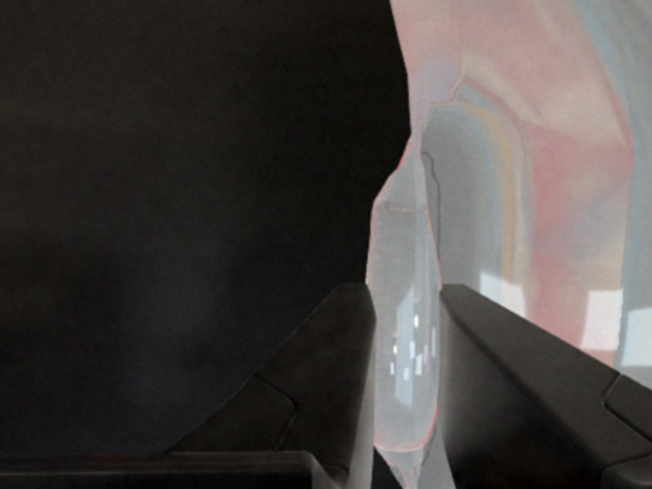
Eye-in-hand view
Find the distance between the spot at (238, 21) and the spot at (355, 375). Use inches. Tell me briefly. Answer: Estimated: 3.3 inches.
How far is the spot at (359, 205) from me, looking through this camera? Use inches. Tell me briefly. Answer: Looks like 5.9 inches.
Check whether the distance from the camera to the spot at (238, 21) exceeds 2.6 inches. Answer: Yes
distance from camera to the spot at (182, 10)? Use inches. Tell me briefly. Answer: 5.3 inches, roughly.
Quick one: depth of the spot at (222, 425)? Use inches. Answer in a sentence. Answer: Its depth is about 2.6 inches.
